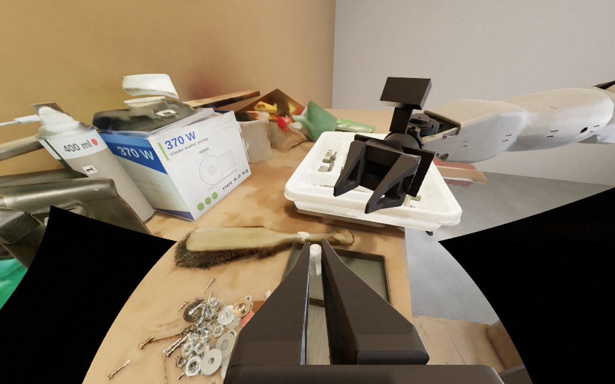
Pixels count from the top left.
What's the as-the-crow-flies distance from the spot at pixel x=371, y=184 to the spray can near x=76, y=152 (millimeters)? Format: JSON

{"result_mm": 468}

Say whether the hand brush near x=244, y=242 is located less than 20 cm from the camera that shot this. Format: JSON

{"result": false}

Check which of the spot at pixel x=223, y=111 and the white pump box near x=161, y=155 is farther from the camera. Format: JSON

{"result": "spot at pixel x=223, y=111"}

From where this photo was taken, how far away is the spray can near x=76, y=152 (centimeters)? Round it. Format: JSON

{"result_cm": 29}

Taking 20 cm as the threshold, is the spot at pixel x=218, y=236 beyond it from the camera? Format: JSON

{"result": true}

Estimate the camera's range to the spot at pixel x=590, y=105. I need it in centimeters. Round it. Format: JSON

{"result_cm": 28}

